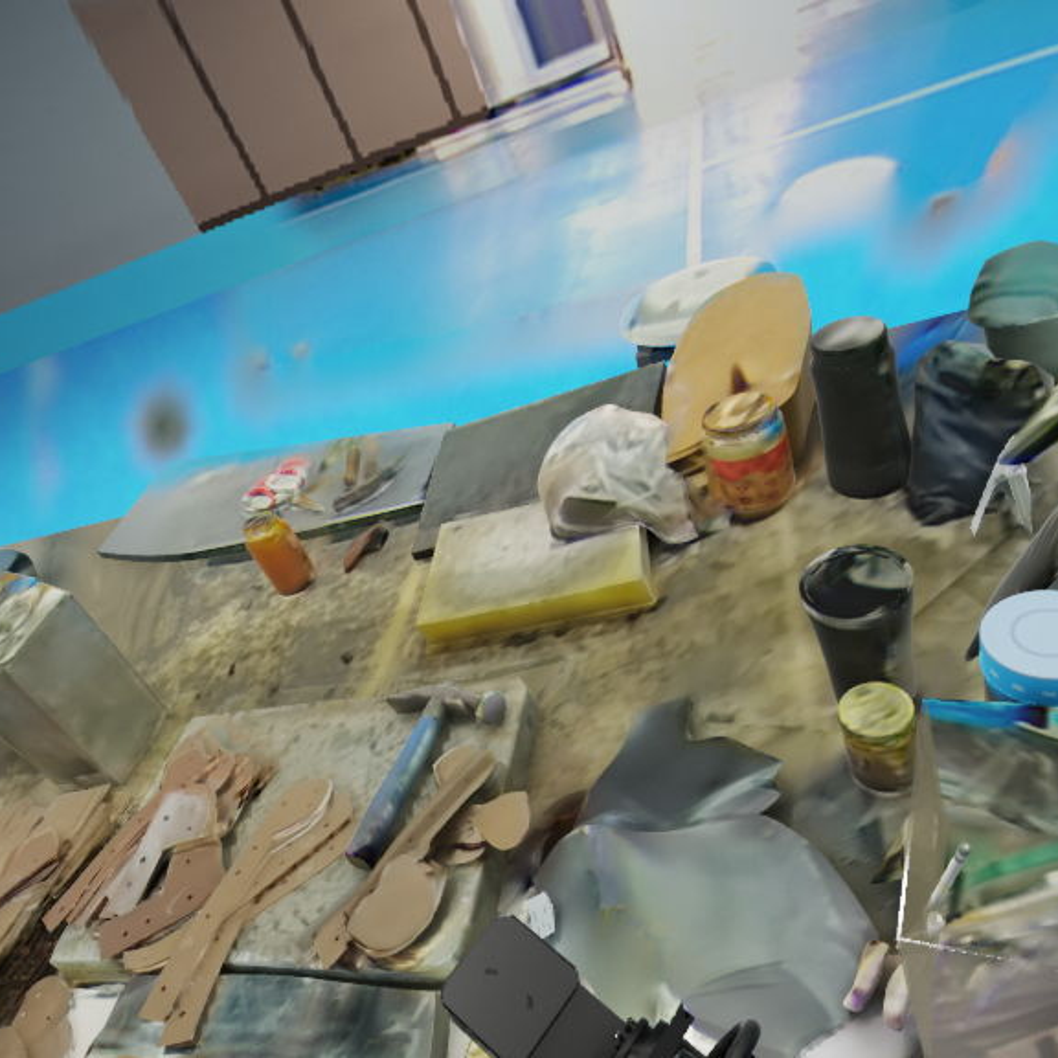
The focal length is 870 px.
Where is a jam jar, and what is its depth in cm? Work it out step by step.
Position in the image: (766, 469)
Opposite edges: (716, 474), (791, 453)
Span in the image = √((791 - 716)² + (474 - 453)²) = 78 px
Physical span ≈ 9.2 cm
Depth = focal length · physical span / span in the image = 870 · 9.2 / 78 = 102.6 cm
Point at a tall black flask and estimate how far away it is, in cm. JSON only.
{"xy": [873, 456], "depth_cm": 98.2}
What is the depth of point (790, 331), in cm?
120.2
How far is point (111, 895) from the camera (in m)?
0.856
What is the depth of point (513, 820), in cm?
76.4
